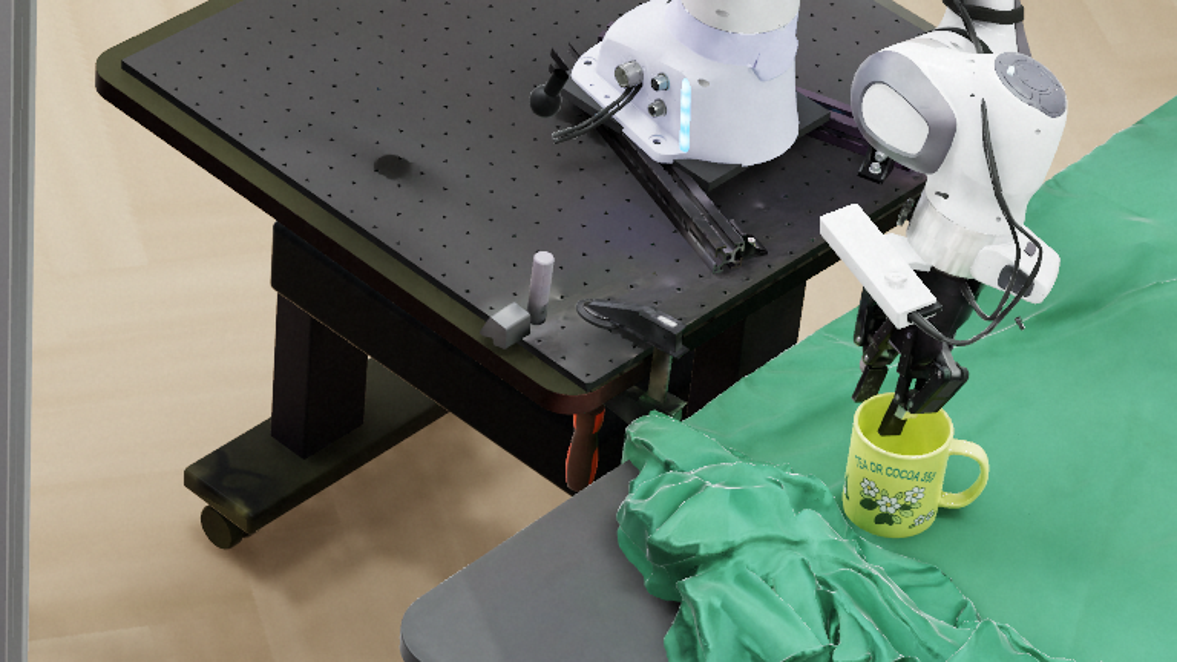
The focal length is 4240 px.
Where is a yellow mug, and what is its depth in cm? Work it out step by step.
Location: (878, 503)
Edges: (847, 458), (986, 479)
Size in pixels = sqrt((986 - 847)**2 + (479 - 458)**2) = 141 px
Physical size ~ 12.2 cm
Depth = focal length * physical size / size in pixels = 4240 * 12.2 / 141 = 366.9 cm
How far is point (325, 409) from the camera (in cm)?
461.2
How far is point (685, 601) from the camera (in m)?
3.531
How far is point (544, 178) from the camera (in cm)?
394.9
